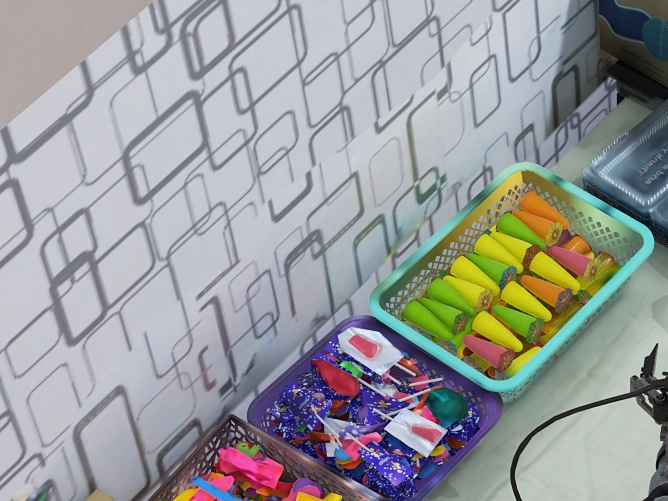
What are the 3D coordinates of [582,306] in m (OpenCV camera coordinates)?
(0.310, 0.069, 2.908)

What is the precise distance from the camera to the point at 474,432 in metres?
2.849

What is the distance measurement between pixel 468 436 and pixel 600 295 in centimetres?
24.1

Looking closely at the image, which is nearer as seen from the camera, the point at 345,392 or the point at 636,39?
the point at 345,392

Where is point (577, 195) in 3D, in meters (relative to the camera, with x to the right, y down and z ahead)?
(0.313, -0.071, 2.987)

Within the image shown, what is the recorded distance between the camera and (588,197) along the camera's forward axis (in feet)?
9.781

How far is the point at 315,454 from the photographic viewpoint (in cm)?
285.5

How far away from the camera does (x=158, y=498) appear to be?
2776 millimetres

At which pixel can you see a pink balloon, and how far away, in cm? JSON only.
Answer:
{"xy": [266, 472], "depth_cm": 278.2}

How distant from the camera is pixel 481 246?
9.724 feet

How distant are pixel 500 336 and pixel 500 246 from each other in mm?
144

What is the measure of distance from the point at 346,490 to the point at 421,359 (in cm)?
21.6

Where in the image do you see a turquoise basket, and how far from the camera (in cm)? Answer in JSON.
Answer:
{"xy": [405, 270], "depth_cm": 293.7}

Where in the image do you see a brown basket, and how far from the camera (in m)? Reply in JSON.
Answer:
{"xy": [246, 428], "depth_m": 2.827}

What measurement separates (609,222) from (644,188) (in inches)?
3.90

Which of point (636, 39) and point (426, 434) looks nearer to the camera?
point (426, 434)

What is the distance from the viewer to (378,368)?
283.9cm

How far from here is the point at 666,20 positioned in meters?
3.035

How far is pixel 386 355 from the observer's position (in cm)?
285.0
